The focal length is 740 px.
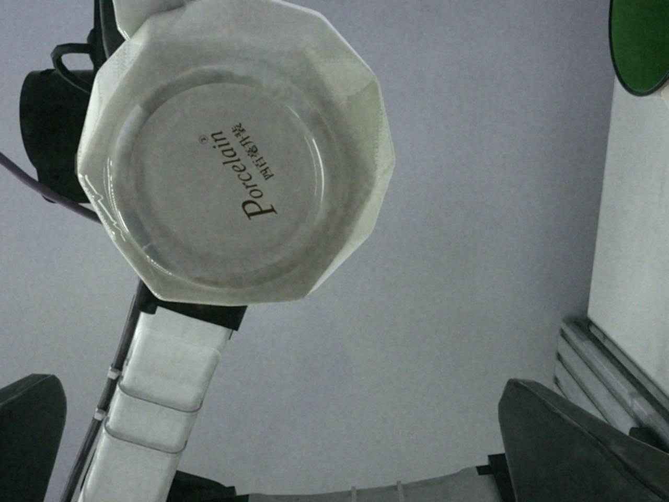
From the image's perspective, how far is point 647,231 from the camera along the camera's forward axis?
0.630m

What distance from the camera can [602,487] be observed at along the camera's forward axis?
106mm

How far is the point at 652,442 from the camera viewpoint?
0.605 metres

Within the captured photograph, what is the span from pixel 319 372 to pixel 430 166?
0.885ft

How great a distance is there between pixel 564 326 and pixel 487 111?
0.841 ft

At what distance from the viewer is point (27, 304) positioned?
0.822m

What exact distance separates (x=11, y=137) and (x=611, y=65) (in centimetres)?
62.8

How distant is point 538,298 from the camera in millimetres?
834

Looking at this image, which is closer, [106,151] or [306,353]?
[106,151]

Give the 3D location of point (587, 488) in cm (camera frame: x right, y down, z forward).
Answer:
(3.8, 3.6, 11.1)

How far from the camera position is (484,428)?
0.880 metres

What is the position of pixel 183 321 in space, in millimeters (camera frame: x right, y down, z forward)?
(-87, 41, 426)

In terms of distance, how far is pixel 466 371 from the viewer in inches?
33.77

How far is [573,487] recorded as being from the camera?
11.6 centimetres

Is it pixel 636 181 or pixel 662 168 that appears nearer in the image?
pixel 662 168

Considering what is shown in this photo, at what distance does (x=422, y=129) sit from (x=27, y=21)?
414mm

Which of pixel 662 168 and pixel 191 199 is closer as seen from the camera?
pixel 191 199
